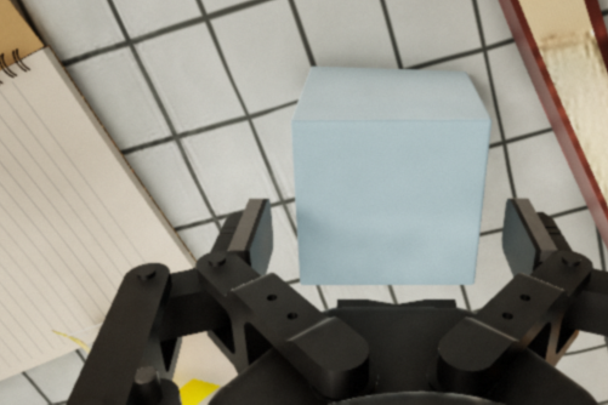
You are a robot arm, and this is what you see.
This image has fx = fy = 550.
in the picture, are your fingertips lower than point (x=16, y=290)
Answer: No
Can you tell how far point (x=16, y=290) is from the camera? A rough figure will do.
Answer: 30 centimeters
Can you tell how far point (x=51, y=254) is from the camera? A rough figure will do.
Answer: 29 centimeters
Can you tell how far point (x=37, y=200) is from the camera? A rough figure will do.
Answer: 28 centimeters
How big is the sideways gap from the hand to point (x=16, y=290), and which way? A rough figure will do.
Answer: 20 centimeters to the left
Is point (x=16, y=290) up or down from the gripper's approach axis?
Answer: Down
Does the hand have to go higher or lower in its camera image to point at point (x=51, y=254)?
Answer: Down
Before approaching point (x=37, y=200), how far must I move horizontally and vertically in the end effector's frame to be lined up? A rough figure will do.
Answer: 17 centimeters to the left / 3 centimeters down
